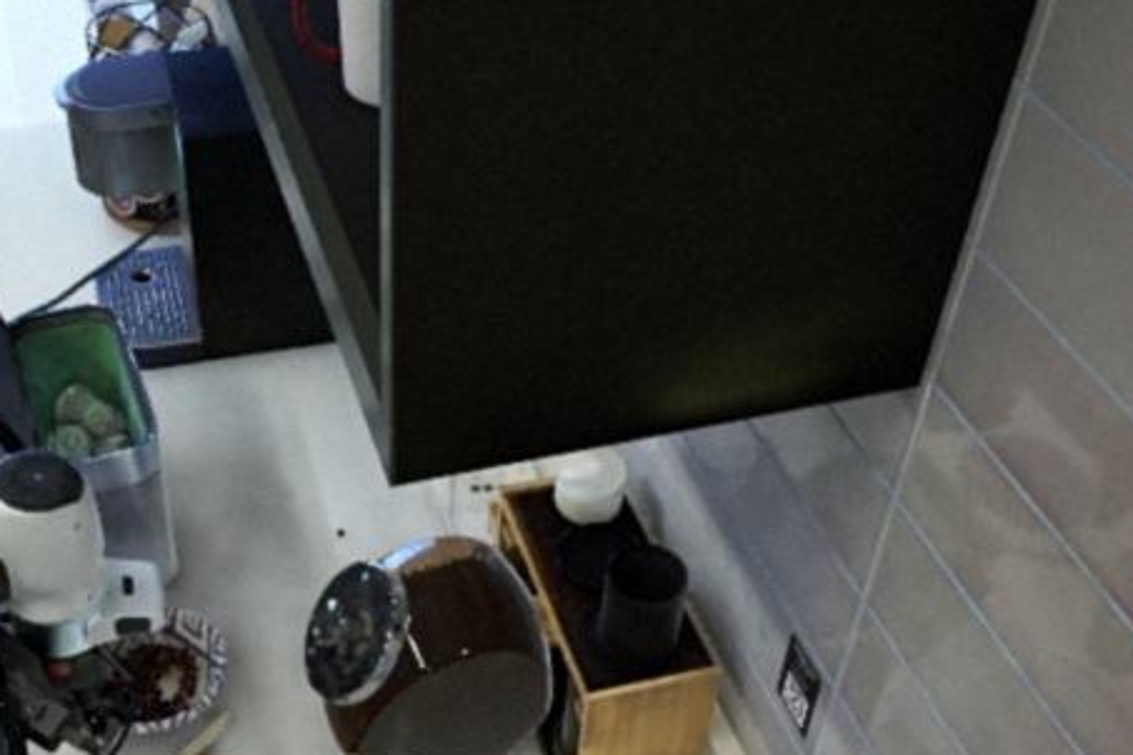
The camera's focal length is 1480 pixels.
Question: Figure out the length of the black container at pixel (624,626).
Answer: 0.11 m

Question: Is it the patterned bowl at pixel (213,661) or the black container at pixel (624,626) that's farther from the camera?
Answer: the patterned bowl

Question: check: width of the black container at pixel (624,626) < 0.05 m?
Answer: no

